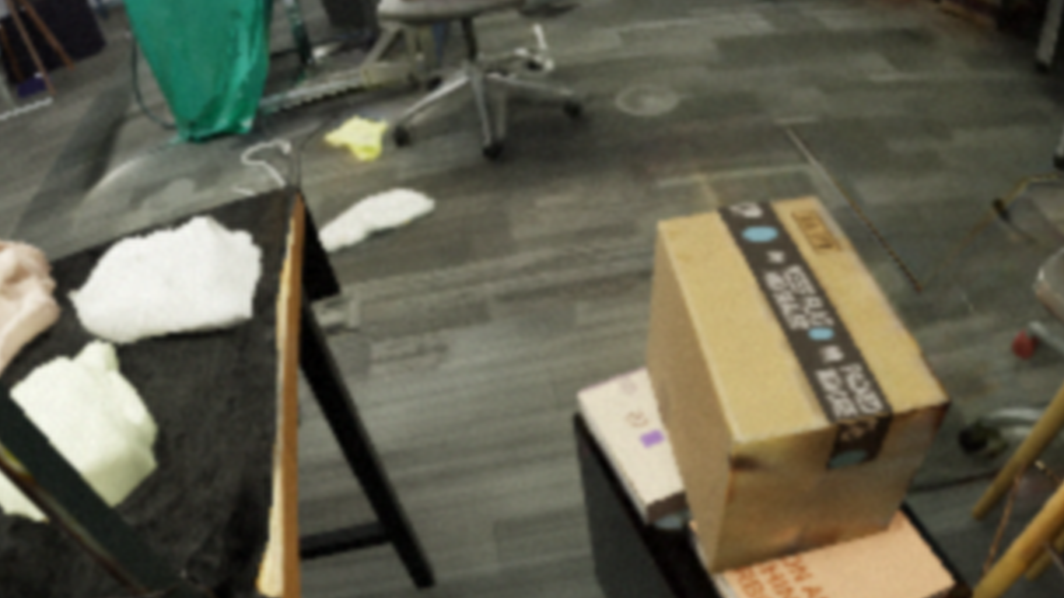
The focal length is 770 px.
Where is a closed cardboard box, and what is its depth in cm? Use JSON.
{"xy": [848, 403], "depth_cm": 66.4}
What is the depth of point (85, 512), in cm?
34.3
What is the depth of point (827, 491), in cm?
74.1
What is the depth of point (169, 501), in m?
0.587
